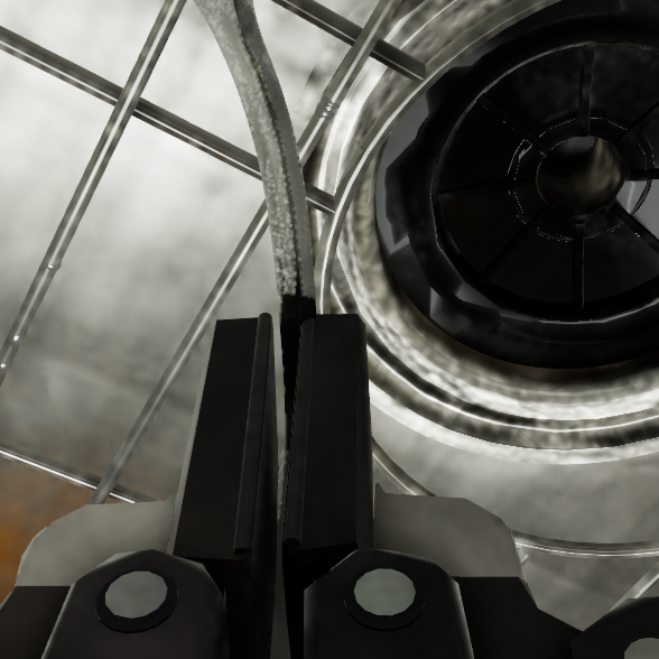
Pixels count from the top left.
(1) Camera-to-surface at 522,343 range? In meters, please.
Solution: Roughly 0.225 m.
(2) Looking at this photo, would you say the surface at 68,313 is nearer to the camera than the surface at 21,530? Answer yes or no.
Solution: Yes.
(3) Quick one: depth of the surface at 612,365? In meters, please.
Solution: Roughly 0.227 m.
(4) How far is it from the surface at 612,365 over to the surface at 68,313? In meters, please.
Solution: Roughly 0.119 m.
